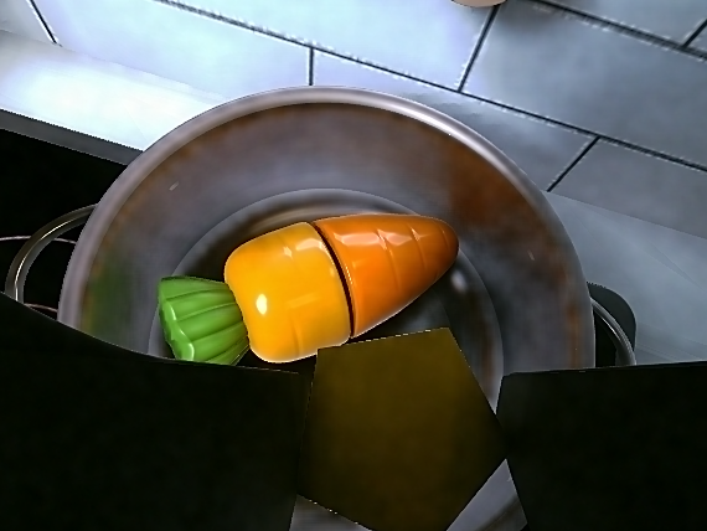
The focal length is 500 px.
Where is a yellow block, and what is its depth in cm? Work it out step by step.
Pixel: (428, 437)
Edge pixels: (354, 522), (448, 328)
Span in pixels = sqrt((448 - 354)**2 + (522 - 328)**2) = 216 px
Actual span ~ 3.9 cm
Depth = focal length * actual span / span in pixels = 500 * 3.9 / 216 = 9.0 cm
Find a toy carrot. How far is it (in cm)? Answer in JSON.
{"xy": [412, 253], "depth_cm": 14.2}
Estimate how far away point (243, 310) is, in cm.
12.8
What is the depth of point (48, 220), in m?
0.165
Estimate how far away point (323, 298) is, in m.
0.129
